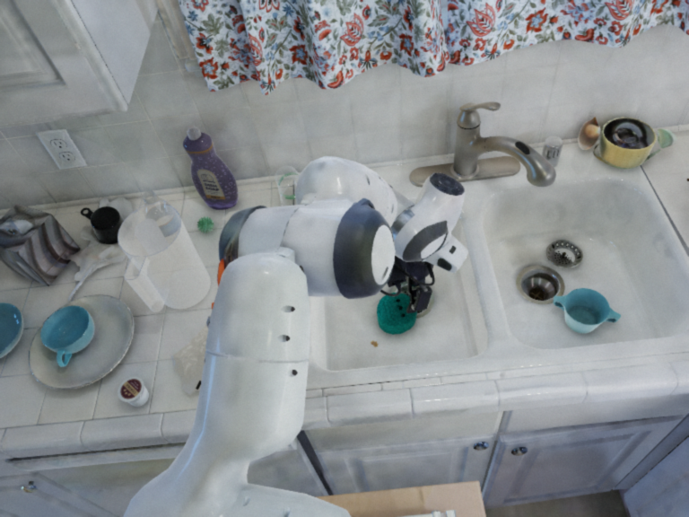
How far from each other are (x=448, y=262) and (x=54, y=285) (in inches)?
35.18

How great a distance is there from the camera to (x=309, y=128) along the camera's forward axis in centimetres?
128.7

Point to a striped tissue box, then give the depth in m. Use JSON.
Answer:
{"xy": [36, 251], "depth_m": 1.228}

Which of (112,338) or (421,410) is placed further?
(112,338)

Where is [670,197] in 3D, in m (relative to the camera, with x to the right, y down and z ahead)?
(0.718, -0.135, 1.230)

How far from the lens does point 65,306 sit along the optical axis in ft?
3.953

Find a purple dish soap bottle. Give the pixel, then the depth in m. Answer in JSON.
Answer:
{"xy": [208, 178], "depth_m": 1.283}

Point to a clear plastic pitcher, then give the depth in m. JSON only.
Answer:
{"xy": [170, 283], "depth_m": 1.118}

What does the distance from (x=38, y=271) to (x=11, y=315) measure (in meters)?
0.109

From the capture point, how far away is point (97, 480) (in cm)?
127.8

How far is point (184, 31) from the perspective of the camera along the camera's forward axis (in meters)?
1.060

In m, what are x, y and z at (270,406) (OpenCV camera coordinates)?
(-0.072, 0.144, 0.545)

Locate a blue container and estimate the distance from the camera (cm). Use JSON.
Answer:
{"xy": [590, 310], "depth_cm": 130.4}

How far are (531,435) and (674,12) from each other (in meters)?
0.871

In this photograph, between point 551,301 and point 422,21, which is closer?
point 422,21

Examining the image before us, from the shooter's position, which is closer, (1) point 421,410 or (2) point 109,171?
(1) point 421,410

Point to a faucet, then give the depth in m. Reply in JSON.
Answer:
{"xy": [466, 144], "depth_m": 1.235}

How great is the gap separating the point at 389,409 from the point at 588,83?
82.8 centimetres

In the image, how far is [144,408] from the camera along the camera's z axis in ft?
3.533

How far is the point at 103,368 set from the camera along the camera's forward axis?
1130mm

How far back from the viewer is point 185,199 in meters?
1.403

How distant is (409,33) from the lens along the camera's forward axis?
1029 mm
